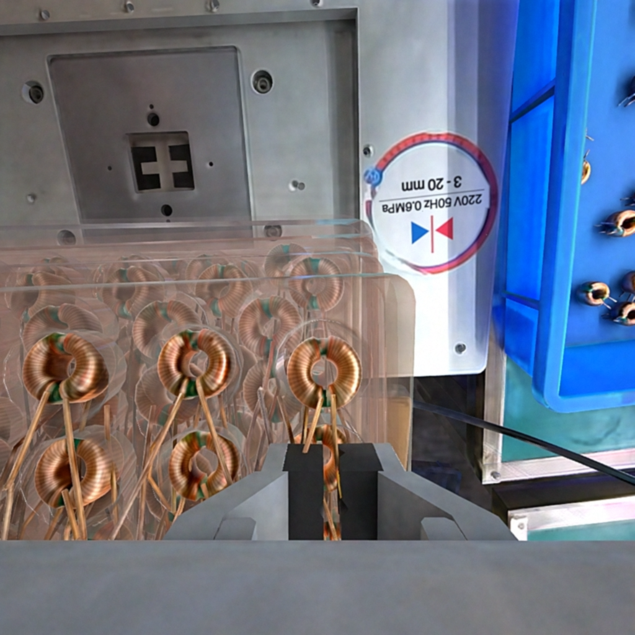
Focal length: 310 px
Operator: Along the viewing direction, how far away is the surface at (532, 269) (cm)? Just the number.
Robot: 24.0
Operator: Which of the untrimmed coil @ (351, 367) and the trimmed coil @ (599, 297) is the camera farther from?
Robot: trimmed coil
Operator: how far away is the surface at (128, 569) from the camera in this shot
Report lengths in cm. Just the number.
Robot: 3.3
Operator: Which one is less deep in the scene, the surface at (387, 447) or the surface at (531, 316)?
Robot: surface at (387, 447)
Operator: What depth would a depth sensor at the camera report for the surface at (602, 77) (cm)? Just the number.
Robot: 24.1
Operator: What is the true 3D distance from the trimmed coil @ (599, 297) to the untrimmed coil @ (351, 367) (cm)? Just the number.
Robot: 30.6
